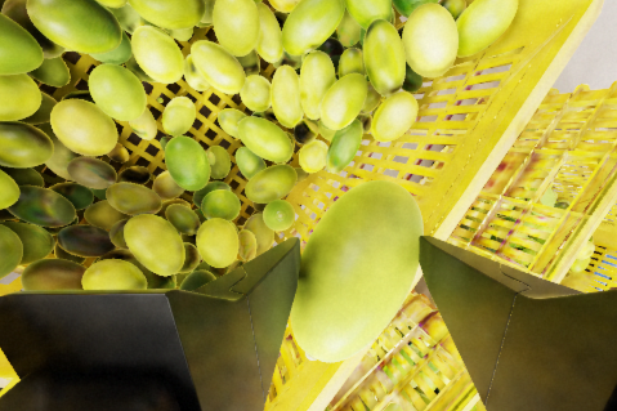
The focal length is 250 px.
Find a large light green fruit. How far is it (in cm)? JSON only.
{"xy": [352, 276], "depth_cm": 9.1}
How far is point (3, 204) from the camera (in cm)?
19.4
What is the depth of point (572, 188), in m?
0.560
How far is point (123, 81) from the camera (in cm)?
21.8
